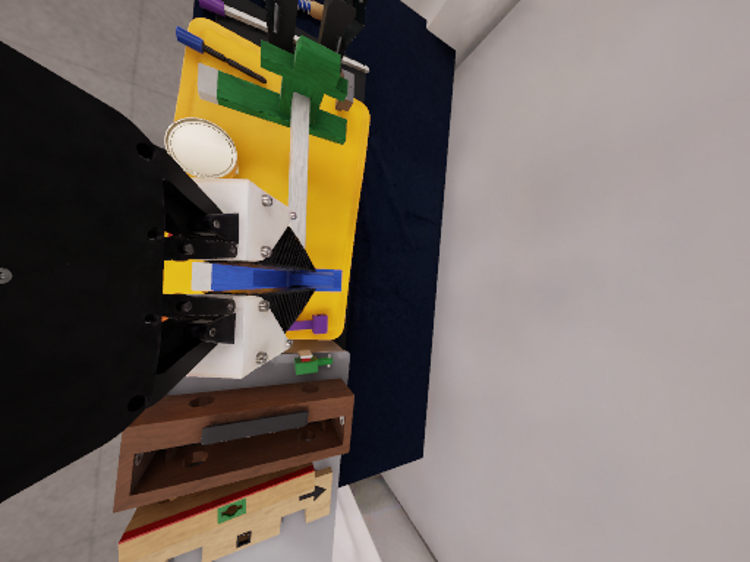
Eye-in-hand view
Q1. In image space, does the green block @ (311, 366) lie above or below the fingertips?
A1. below

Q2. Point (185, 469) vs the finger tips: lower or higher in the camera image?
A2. lower

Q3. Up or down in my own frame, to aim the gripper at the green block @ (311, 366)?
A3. down

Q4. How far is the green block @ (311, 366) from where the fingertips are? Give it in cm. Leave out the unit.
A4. 17.9

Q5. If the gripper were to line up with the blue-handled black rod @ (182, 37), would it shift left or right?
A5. left

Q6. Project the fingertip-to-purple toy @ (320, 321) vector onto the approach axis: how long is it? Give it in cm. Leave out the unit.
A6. 12.4

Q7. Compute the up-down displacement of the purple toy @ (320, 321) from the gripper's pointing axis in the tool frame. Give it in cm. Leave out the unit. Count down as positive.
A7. 6.7

